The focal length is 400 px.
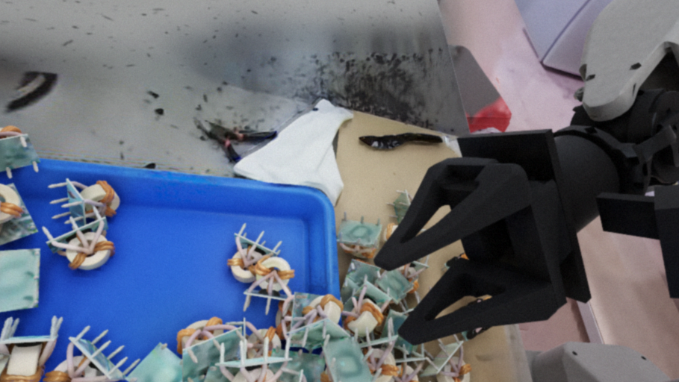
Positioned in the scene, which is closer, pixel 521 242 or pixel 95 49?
pixel 521 242

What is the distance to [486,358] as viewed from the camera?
1.109 ft

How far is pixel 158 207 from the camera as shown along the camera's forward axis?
348mm

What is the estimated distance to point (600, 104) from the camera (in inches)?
9.86

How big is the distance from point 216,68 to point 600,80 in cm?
39.3

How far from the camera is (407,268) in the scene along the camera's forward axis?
34.8 cm

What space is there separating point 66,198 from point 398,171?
0.30 m

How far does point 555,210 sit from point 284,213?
0.774 ft

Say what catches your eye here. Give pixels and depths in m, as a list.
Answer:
- white cloth (305, 161): 0.392 m
- coil component (25, 352): 0.249 m

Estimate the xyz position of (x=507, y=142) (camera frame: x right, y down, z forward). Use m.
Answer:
(0.093, -0.027, 0.211)

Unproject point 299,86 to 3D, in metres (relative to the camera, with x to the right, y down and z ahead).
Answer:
(-0.047, -0.129, 0.492)

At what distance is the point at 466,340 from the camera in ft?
1.08

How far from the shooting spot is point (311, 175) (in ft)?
1.24

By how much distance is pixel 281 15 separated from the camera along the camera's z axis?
1.878 ft

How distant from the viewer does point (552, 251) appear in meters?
0.20

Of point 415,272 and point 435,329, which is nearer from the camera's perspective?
point 435,329

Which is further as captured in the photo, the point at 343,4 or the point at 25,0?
the point at 343,4

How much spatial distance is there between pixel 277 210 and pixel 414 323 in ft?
0.63
